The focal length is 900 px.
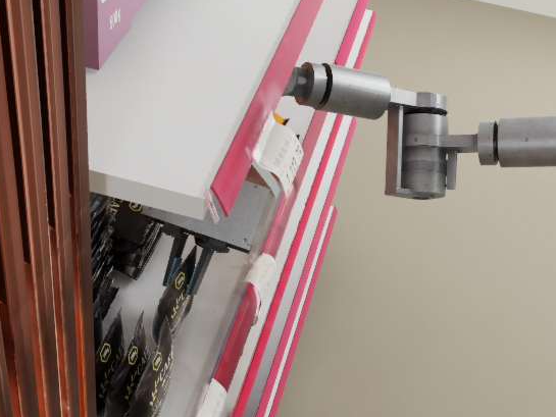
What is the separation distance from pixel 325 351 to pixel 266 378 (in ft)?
2.556

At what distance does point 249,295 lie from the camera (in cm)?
129.8

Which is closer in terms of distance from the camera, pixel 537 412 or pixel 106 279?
pixel 106 279

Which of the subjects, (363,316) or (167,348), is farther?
(363,316)

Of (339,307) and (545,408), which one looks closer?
(545,408)

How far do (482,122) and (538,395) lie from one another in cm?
187.9

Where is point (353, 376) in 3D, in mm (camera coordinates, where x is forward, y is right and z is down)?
(2823, 235, 525)

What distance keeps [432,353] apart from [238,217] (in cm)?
192.1

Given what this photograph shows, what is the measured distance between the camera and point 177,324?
1.169 m

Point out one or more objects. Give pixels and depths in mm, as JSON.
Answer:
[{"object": "black coffee bag", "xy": [120, 409], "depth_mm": 1048}]

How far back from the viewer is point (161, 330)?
3.519ft

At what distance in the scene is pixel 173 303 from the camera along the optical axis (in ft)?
3.717

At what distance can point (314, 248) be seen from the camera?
248.9 centimetres

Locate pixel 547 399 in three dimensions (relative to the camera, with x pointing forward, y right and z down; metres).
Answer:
(2.846, 0.844, 0.598)

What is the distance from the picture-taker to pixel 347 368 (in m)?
2.844

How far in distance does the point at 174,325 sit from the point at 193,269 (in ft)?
0.249

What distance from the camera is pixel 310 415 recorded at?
2.698 m

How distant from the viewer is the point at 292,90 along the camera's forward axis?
1.112 meters
